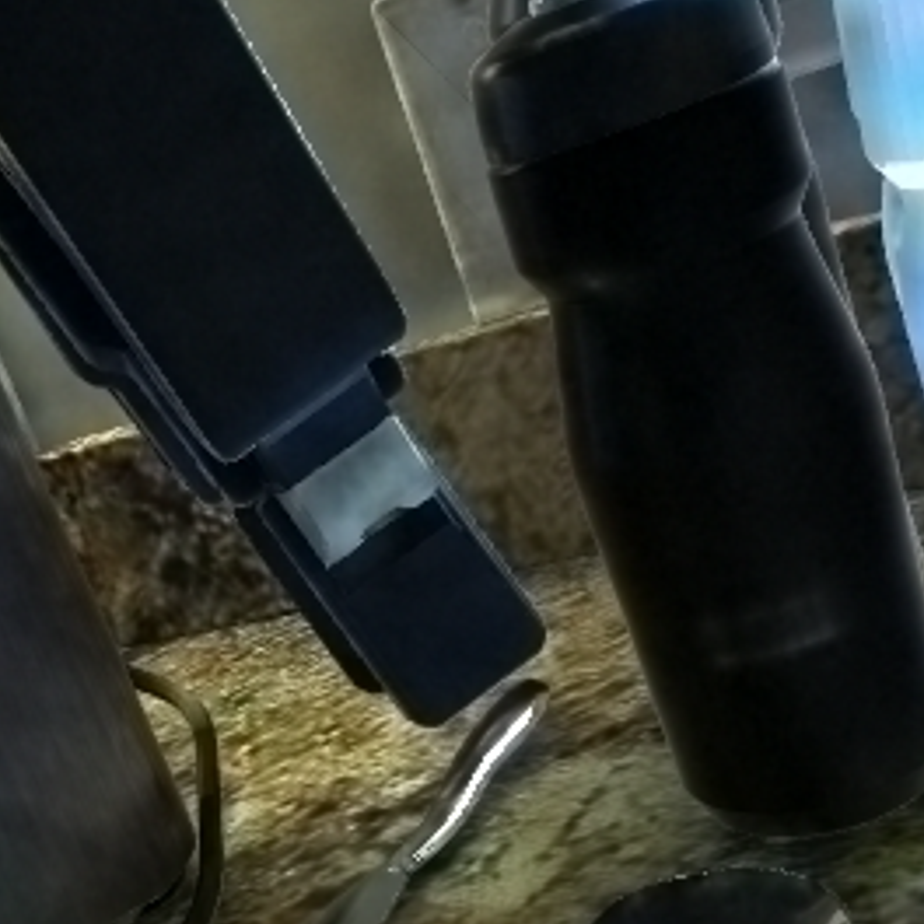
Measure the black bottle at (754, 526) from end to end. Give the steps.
True size ≈ 17.6 cm
Opposite edges: (636, 126), (844, 829)
Apparent size = √((844 - 636)² + (829 - 126)²) = 733 px
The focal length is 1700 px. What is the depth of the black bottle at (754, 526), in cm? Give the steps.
Depth = focal length · true size / apparent size = 1700 · 17.6 / 733 = 40.8 cm
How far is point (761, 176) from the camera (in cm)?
37.0
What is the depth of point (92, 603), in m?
0.511
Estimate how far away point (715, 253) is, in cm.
37.5
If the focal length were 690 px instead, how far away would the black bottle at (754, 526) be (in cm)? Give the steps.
Depth = focal length · true size / apparent size = 690 · 17.6 / 733 = 16.6 cm
